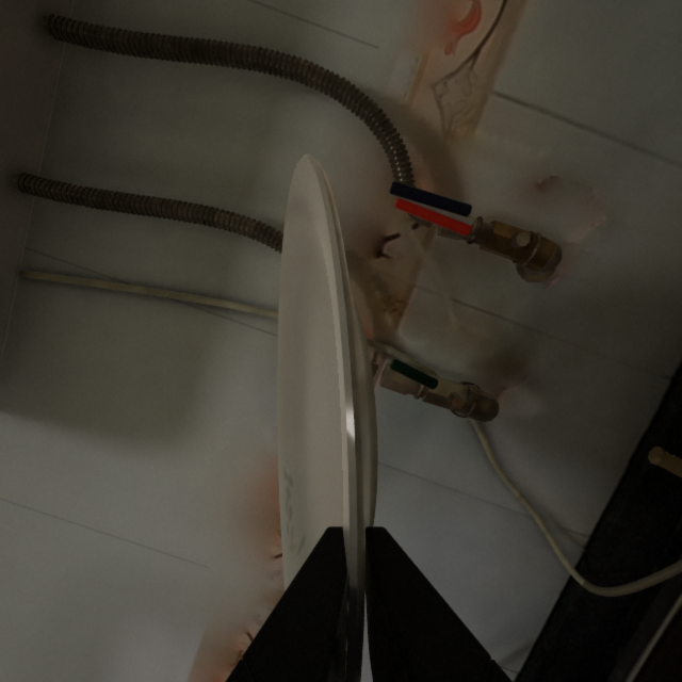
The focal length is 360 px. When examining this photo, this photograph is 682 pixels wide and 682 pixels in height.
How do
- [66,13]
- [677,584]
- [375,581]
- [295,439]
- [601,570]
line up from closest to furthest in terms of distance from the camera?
[375,581] → [295,439] → [66,13] → [677,584] → [601,570]

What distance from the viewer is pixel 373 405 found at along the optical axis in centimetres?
10.3

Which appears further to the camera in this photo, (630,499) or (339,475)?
(630,499)

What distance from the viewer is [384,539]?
7.0cm

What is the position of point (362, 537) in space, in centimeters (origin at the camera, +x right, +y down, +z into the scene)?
(0.3, 3.1, 5.7)

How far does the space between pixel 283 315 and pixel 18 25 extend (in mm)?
347

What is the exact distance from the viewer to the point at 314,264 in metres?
0.15

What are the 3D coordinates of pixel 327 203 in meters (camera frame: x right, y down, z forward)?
(-0.003, -0.029, 0.078)

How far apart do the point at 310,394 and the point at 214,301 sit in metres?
0.23

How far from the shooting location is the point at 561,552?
0.41 m

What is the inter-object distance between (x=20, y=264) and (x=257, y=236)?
0.27m

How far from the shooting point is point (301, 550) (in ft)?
0.58

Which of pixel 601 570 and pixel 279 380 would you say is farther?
pixel 601 570

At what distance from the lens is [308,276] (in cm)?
17.3

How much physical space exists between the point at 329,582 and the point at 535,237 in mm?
343

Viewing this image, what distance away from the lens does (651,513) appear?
15.72 inches

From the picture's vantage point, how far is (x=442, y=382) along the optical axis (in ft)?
1.15

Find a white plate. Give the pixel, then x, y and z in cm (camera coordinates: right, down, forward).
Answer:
(317, 311), at (-1.1, -1.3, 16.6)
